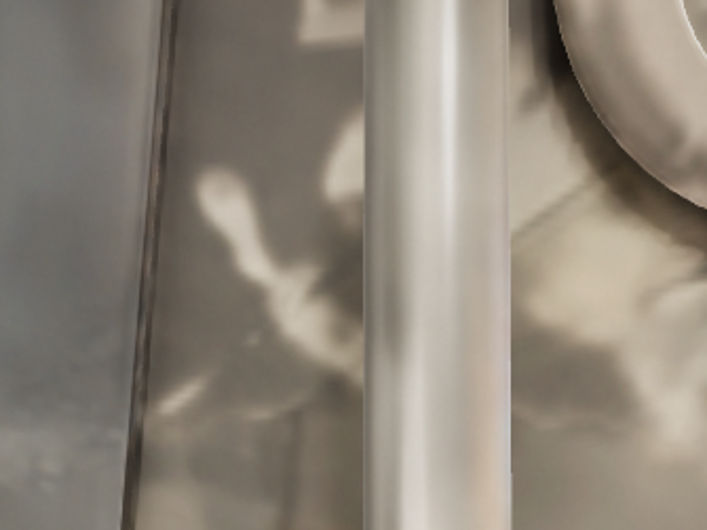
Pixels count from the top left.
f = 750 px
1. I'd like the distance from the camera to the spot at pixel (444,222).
0.059 meters
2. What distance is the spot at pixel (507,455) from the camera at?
0.067 meters
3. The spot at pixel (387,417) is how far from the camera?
0.064 meters
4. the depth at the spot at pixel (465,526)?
0.065 meters
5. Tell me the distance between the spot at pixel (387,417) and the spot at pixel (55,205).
0.085 meters
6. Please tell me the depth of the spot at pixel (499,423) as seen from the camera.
0.065 meters
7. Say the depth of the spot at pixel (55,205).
0.128 meters
